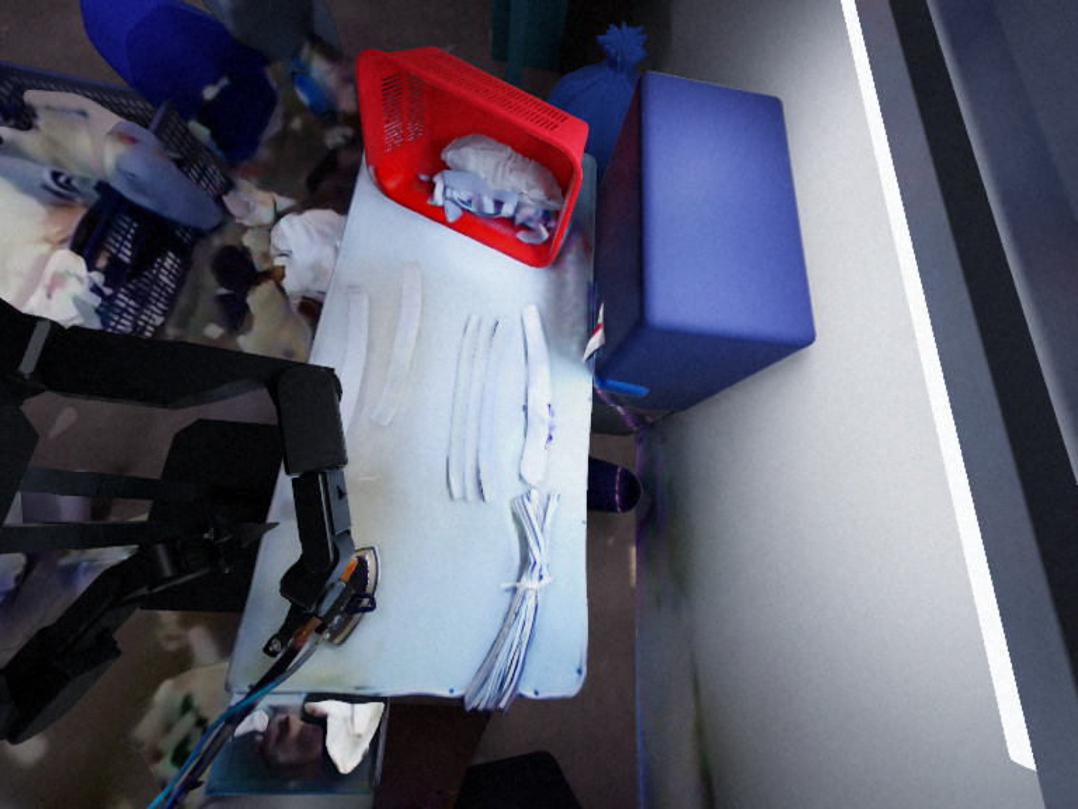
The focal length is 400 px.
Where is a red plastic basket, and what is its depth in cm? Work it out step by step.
Pixel: (563, 138)
Endpoints: (358, 97), (575, 200)
Size in the image = sqrt((575 - 358)^2 + (200 - 97)^2) = 240 px
True size: about 57.9 cm
Depth = focal length * true size / size in the image = 400 * 57.9 / 240 = 96.5 cm
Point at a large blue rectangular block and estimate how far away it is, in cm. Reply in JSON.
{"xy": [710, 240], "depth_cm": 82.5}
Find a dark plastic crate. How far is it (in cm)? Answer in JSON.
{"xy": [127, 247], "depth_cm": 149.4}
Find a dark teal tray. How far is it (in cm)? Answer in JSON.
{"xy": [242, 761], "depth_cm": 77.5}
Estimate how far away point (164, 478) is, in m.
1.32
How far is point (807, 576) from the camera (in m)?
0.81
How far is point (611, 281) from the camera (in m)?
1.02
